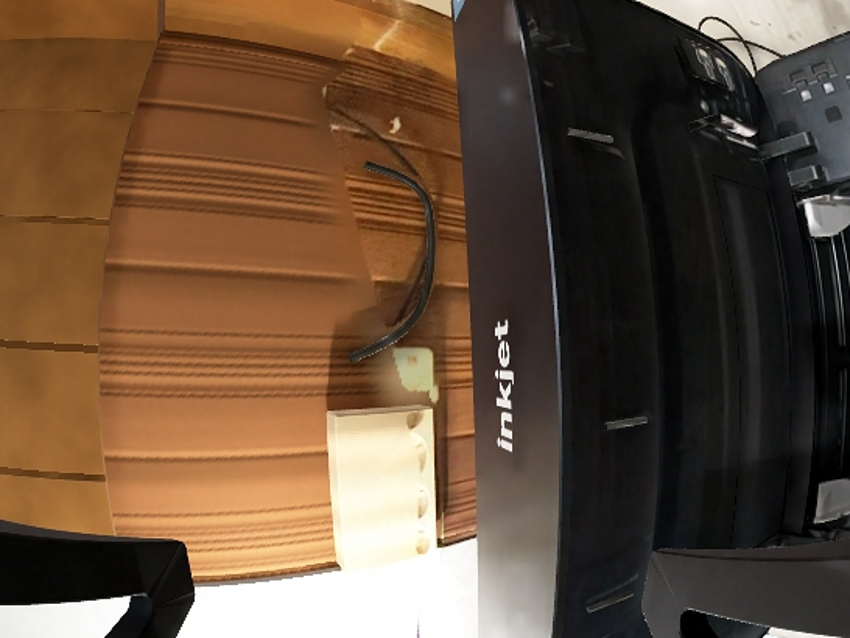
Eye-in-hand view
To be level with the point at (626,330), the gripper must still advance 9.5 centimetres.
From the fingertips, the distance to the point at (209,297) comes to 30.7 centimetres.
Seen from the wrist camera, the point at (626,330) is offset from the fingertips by 8.3 centimetres to the right.
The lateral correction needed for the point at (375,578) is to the left.
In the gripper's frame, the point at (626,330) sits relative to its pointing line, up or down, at 5.2 centimetres up.
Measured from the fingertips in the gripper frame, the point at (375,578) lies 5.4 centimetres to the left, 17.3 centimetres down and 28.7 centimetres forward.
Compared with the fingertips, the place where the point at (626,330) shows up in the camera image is higher.
